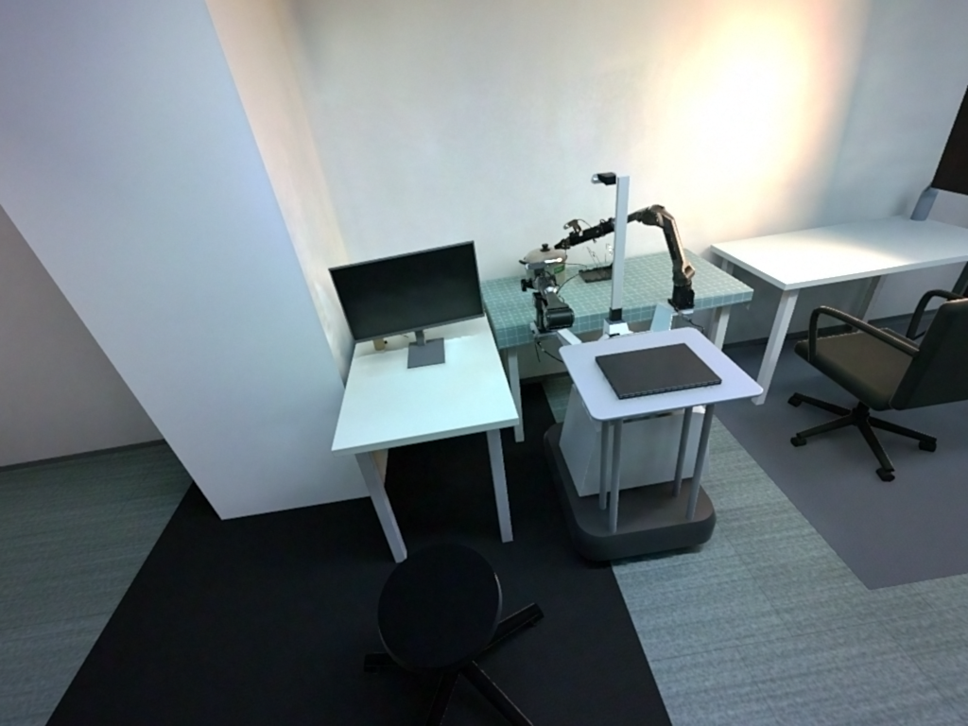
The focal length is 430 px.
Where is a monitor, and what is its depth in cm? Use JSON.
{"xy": [438, 283], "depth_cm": 164.0}
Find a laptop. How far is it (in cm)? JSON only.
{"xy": [624, 378], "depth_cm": 134.7}
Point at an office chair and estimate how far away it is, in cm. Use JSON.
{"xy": [872, 354], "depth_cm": 192.3}
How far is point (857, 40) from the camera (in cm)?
198.7
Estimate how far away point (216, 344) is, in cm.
160.9
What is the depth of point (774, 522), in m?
1.780
